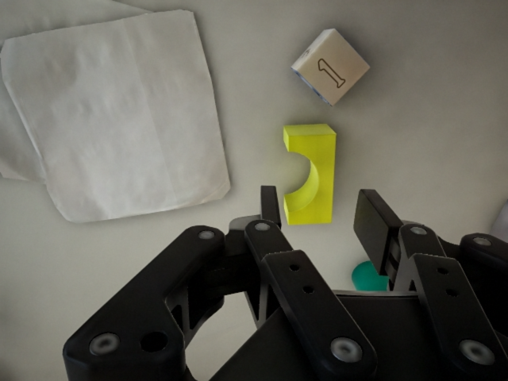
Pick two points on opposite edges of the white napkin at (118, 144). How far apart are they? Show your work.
Actual size: about 12.5 cm
Edges: (96, 23), (131, 215)
Size in pixels = sqrt((131 - 96)^2 + (215 - 23)^2) = 195 px
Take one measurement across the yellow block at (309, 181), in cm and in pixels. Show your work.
Actual size: about 6.5 cm
Edges: (309, 124), (310, 223)
Size in pixels = sqrt((310 - 309)^2 + (223 - 124)^2) = 99 px
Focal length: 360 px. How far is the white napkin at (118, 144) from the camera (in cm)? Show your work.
Distance = focal length * actual size / size in pixels = 360 * 12.5 / 195 = 23.1 cm
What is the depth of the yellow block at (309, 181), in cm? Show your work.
Distance = focal length * actual size / size in pixels = 360 * 6.5 / 99 = 23.6 cm
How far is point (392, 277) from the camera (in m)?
0.129
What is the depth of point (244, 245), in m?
0.120
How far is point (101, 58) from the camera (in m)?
0.218
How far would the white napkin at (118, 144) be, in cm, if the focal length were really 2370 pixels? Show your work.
Distance = focal length * actual size / size in pixels = 2370 * 12.5 / 195 = 151.9 cm
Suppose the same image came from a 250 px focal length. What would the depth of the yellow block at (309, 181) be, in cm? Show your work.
Distance = focal length * actual size / size in pixels = 250 * 6.5 / 99 = 16.4 cm
